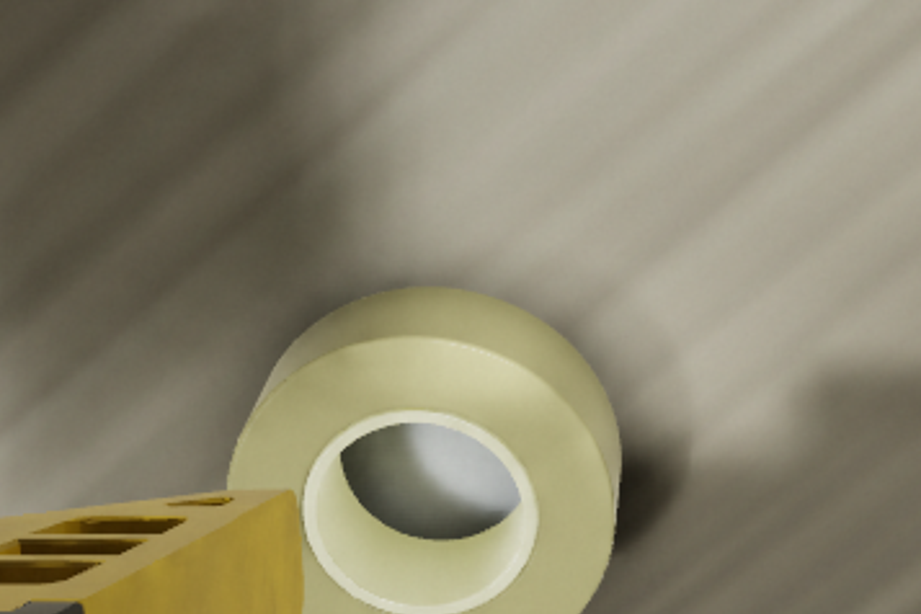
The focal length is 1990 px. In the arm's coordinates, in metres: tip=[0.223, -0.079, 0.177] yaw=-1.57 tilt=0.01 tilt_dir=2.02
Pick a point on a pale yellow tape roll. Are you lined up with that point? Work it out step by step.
Pale yellow tape roll: pixel (406, 504)
Going straight down, the gripper lands at: (670, 230)
Error right in the picture ≈ -0.040 m
Error up in the picture ≈ -0.044 m
Picture right, in the arm's axes = (cos(yaw), sin(yaw)) = (cos(-1.57), sin(-1.57)) = (0.001, -1.000)
Picture up, in the arm's axes = (-sin(yaw), cos(yaw)) = (1.000, 0.001)
Move = error right × picture right + error up × picture up = -0.040 × (0.001, -1.000) + (-0.044) × (1.000, 0.001) = (-0.044, 0.040) m
Goal = tip + move = (0.223, -0.079) + (-0.044, 0.040) = (0.179, -0.039) m
Distance to move = √((-0.044)² + 0.040²) = 0.059 m
Lined up (within 0.02 m)? 0.059 ≥ 0.02, so no
